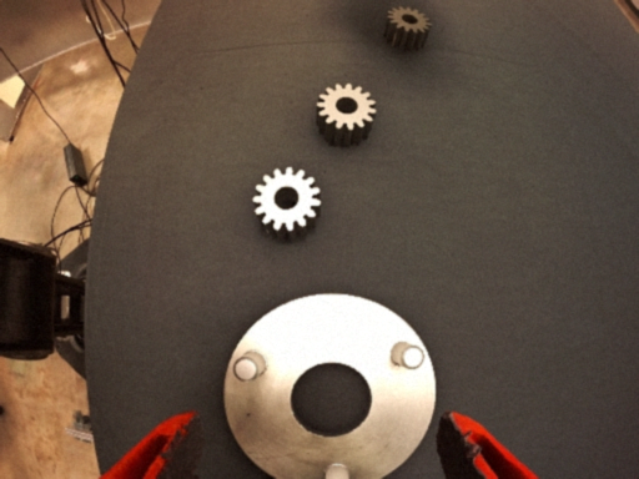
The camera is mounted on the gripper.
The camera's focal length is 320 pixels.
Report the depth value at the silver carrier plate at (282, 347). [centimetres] About 18.8 centimetres.
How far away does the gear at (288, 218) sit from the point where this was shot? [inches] About 7.5 inches.
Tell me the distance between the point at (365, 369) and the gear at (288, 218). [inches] About 4.1 inches.
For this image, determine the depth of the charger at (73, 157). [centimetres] About 111.5 centimetres.
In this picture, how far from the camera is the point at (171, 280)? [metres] About 0.205 metres.
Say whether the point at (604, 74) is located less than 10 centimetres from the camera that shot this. No.
